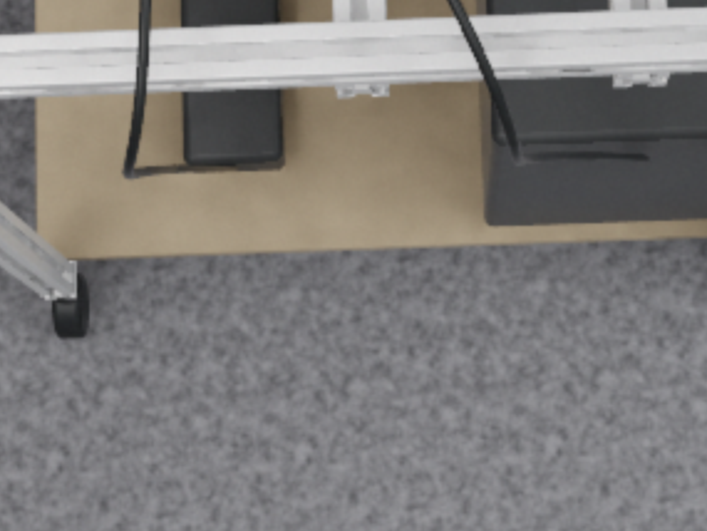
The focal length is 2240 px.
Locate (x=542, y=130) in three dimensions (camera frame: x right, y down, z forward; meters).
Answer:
(0.093, -0.067, 1.107)

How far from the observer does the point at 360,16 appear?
84.5 centimetres

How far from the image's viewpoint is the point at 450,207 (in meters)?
1.369

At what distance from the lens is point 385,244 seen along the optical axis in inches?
53.83

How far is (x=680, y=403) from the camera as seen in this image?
1.434m

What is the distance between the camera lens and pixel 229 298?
1.456 m

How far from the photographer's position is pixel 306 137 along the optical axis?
137.9 centimetres

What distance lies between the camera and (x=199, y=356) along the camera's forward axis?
1451 mm

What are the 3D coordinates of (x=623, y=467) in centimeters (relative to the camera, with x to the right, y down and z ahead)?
(17.2, 12.9, 142.9)

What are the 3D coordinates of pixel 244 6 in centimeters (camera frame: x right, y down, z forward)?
(-6.6, -15.7, 135.5)

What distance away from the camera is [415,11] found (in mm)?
1387

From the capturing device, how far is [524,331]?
1.444m

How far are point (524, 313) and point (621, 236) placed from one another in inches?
4.35

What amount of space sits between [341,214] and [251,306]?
0.117m

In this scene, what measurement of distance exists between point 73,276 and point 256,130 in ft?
0.499
